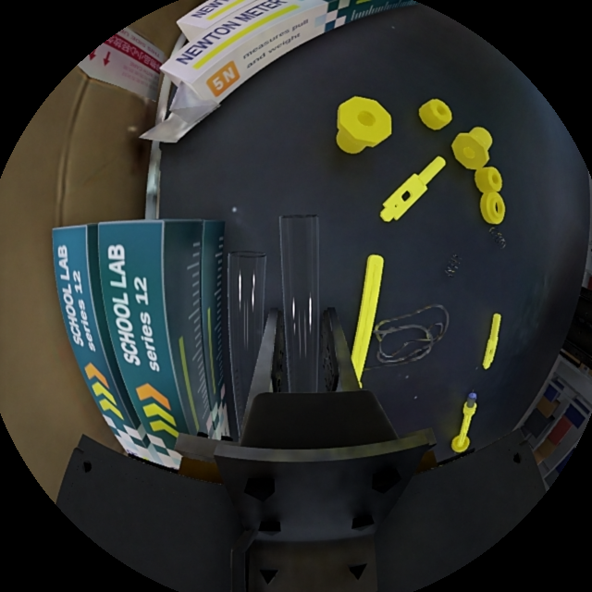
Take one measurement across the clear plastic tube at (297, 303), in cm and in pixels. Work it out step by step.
True size ~ 1.8 cm
Endpoints: (283, 304), (319, 303)
Size in pixels = sqrt((319 - 283)**2 + (304 - 303)**2) = 36 px
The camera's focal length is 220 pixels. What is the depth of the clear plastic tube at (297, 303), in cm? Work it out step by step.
Depth = focal length * true size / size in pixels = 220 * 1.8 / 36 = 11.0 cm
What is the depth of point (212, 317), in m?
0.108
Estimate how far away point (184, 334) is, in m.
0.077
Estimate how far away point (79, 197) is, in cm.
6.3
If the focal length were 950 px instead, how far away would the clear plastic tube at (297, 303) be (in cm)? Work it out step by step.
Depth = focal length * true size / size in pixels = 950 * 1.8 / 36 = 47.5 cm
